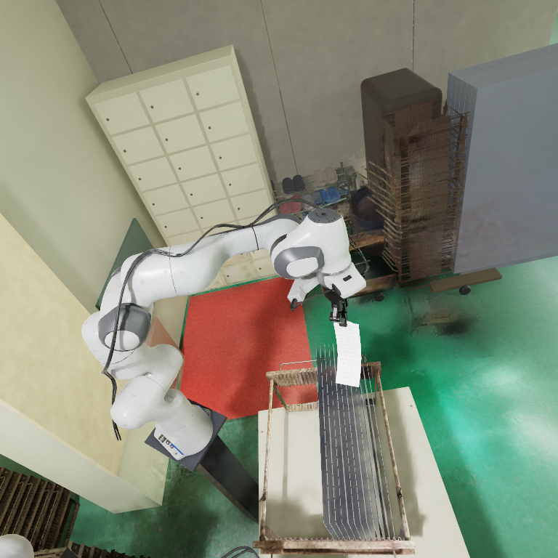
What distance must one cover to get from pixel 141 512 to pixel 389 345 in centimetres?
184.9

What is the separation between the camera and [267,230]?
84.3 cm

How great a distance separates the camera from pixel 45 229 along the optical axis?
5.652ft

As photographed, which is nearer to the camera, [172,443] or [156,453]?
[172,443]

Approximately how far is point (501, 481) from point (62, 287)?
233.0 centimetres

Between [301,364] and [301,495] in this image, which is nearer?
[301,495]

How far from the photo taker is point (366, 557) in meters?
1.058

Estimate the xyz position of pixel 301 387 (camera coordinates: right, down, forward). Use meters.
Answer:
(0.149, 0.731, 2.406)

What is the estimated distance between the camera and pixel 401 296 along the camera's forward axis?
2780 mm

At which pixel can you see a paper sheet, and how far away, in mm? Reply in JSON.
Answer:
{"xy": [347, 351], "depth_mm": 1049}

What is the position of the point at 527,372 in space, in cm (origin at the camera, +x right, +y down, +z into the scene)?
(148.9, 55.9, 213.8)

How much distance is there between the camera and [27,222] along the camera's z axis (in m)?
1.623

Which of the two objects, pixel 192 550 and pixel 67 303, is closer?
pixel 67 303

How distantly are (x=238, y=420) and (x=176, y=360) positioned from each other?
1.462 m

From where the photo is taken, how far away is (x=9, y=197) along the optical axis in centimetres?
154.8

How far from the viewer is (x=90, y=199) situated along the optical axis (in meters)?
2.152

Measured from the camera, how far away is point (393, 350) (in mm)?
2455

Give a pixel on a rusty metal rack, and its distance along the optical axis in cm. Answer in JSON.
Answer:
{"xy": [312, 376], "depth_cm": 131.7}

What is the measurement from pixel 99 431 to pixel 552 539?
2.111 metres
